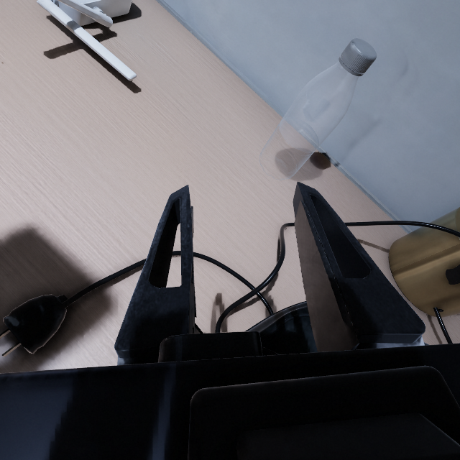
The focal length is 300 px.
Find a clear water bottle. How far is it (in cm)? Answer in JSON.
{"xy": [323, 115], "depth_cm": 31.7}
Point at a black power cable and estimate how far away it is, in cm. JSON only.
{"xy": [34, 315], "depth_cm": 22.9}
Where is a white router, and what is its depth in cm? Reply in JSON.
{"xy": [77, 12], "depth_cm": 39.9}
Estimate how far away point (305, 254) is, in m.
0.101
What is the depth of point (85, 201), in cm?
30.6
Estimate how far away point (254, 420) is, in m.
0.038
